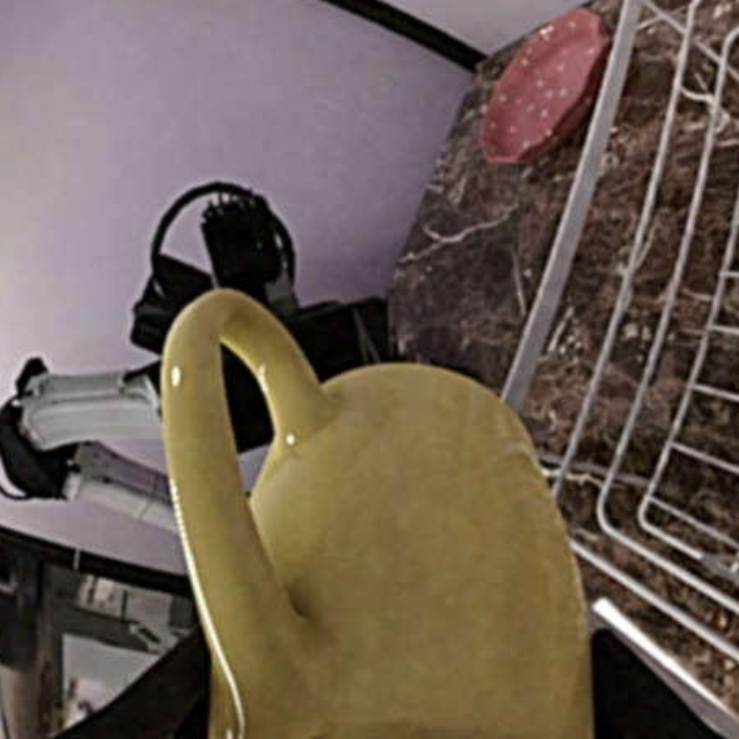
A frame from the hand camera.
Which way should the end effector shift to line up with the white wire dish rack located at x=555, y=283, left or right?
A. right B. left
A. right
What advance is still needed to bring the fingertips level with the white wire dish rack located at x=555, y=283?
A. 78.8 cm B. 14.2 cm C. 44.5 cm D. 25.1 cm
B. 14.2 cm
